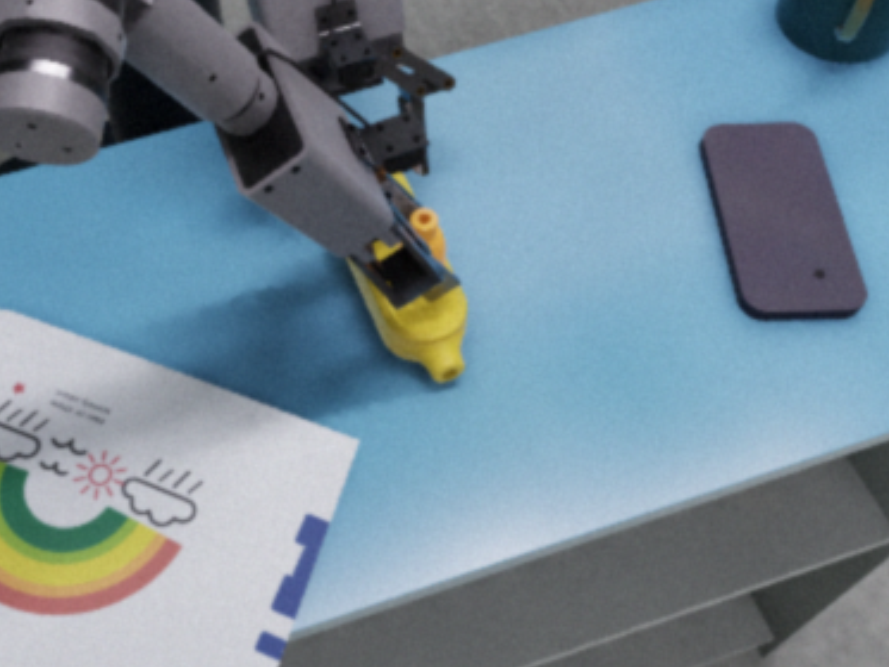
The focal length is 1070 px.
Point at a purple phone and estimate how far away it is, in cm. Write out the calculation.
Location: (799, 227)
Opposite edges: (720, 236), (838, 207)
Apparent size = sqrt((838 - 720)^2 + (236 - 207)^2) = 122 px
True size: about 8.7 cm
Distance from the camera = focal length * true size / apparent size = 1070 * 8.7 / 122 = 76.3 cm
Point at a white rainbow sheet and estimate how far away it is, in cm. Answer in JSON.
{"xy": [120, 489], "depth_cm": 66.2}
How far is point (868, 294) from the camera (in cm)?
72.4
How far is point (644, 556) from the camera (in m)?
1.056
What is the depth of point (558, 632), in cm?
102.1
